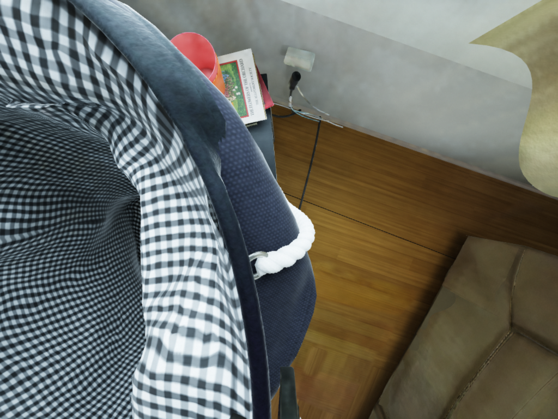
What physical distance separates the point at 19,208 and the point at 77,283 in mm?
151

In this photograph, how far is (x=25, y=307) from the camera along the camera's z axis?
28.6 cm

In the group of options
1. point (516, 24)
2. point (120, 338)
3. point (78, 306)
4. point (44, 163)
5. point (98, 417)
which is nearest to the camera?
point (516, 24)

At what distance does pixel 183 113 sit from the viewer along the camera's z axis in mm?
76

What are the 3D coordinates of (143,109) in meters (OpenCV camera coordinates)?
(-0.056, -0.041, 0.095)

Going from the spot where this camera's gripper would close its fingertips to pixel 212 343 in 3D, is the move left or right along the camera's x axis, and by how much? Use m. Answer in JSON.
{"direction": "left", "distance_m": 0.022}

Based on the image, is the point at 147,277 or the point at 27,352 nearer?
the point at 147,277

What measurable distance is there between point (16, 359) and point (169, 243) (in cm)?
31.1

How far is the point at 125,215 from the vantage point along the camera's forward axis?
47.2cm

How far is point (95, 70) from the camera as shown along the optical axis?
98 millimetres

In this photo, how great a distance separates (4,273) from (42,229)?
0.060m

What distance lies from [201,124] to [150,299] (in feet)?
0.301

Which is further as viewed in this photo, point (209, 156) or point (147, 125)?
point (147, 125)

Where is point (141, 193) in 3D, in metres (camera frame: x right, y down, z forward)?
(-0.077, -0.009, 0.130)

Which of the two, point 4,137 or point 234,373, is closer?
point 234,373

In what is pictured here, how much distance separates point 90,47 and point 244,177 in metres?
0.076

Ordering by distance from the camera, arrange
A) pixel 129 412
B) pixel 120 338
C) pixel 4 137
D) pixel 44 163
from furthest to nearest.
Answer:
pixel 120 338, pixel 129 412, pixel 44 163, pixel 4 137

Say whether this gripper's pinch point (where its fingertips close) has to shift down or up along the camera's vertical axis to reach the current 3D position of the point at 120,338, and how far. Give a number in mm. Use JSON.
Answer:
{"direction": "down", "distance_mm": 115}

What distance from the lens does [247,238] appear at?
0.111m

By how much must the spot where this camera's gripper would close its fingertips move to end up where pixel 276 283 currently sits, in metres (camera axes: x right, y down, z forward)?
(0.004, -0.044, 0.022)

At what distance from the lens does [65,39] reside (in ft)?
0.305

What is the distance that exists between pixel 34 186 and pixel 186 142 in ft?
1.014

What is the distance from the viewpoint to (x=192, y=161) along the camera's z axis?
0.090 m

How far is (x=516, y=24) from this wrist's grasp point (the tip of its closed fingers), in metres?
0.295

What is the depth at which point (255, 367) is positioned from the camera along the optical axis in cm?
8.0

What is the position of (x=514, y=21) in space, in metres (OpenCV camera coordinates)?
(0.172, -0.138, 0.170)

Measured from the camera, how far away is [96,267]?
0.383m
